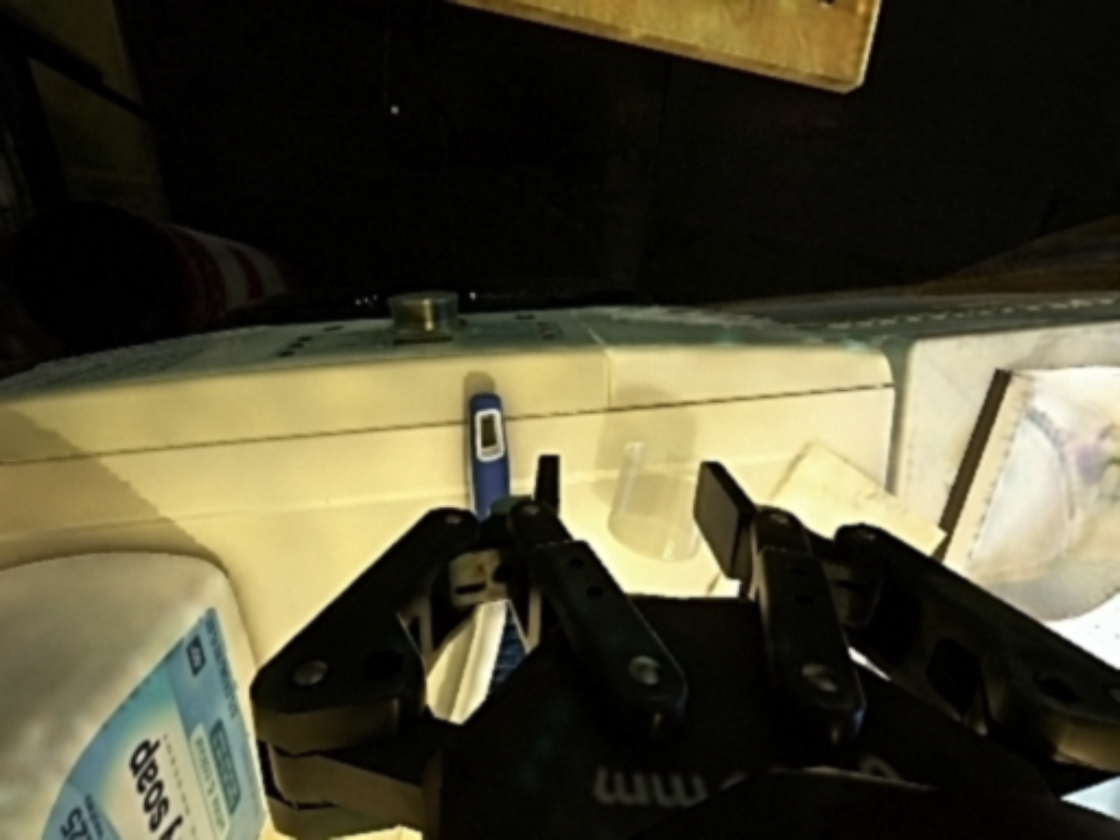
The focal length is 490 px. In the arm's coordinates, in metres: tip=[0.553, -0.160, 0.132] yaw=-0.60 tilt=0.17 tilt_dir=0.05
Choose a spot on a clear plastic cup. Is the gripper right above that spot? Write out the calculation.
Clear plastic cup: pixel (642, 488)
Where the gripper would land: (558, 398)
Error right in the image ≈ 0.045 m
Error up in the image ≈ -0.045 m
Image right, in the arm's axes = (cos(yaw), sin(yaw)) = (cos(-0.60), sin(-0.60)) = (0.825, -0.565)
Image up, in the arm's axes = (-sin(yaw), cos(yaw)) = (0.565, 0.825)
Move = error right × image right + error up × image up = 0.045 × (0.825, -0.565) + (-0.045) × (0.565, 0.825) = (0.012, -0.063) m
Target = tip + move = (0.553, -0.160) + (0.012, -0.063) = (0.565, -0.223) m
Length of the move = √(0.012² + (-0.063)²) = 0.064 m
Lined up (within 0.02 m)? 0.064 ≥ 0.02, so no
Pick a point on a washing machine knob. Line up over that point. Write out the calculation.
Washing machine knob: pixel (423, 316)
Where the gripper would land: (558, 398)
Error right in the image ≈ -0.092 m
Error up in the image ≈ 0.048 m
Image right, in the arm's axes = (cos(yaw), sin(yaw)) = (cos(-0.60), sin(-0.60)) = (0.825, -0.565)
Image up, in the arm's axes = (-sin(yaw), cos(yaw)) = (0.565, 0.825)
Move = error right × image right + error up × image up = -0.092 × (0.825, -0.565) + 0.048 × (0.565, 0.825) = (-0.049, 0.092) m
Target = tip + move = (0.553, -0.160) + (-0.049, 0.092) = (0.504, -0.068) m
Length of the move = √((-0.049)² + 0.092²) = 0.104 m
Lined up to begin with (within 0.02 m)? 0.104 ≥ 0.02, so no
